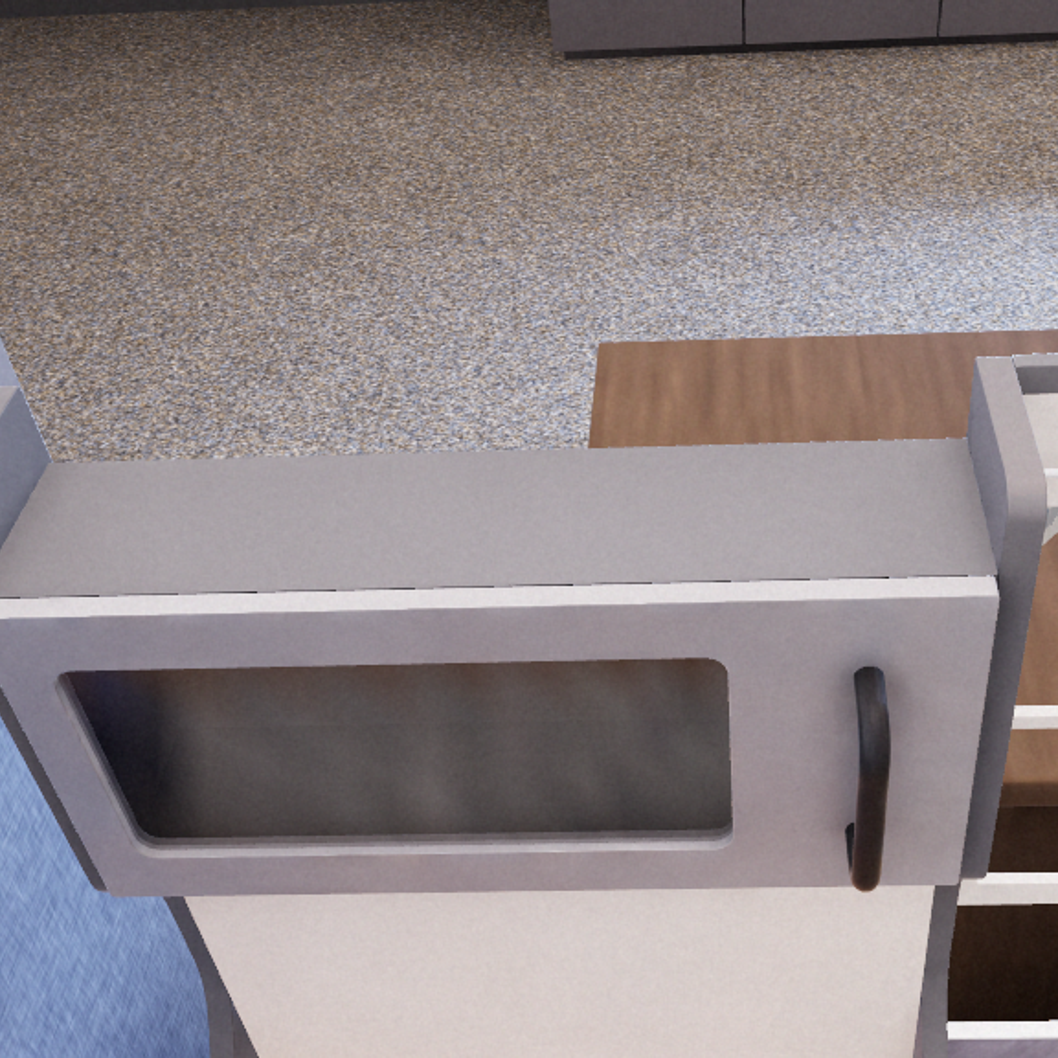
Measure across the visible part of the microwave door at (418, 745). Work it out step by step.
Real size ~ 32.1 cm
Edges: (36, 754), (980, 732)
Size in the image = sqrt((980 - 36)**2 + (754 - 732)**2) = 944 px
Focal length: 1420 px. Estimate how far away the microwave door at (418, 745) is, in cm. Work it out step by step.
Depth = focal length * real size / size in the image = 1420 * 32.1 / 944 = 48.3 cm
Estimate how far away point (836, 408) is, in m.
1.08
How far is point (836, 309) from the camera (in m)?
2.43
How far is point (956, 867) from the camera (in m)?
0.52
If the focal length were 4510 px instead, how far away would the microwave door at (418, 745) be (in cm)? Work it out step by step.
Depth = focal length * real size / size in the image = 4510 * 32.1 / 944 = 153.4 cm
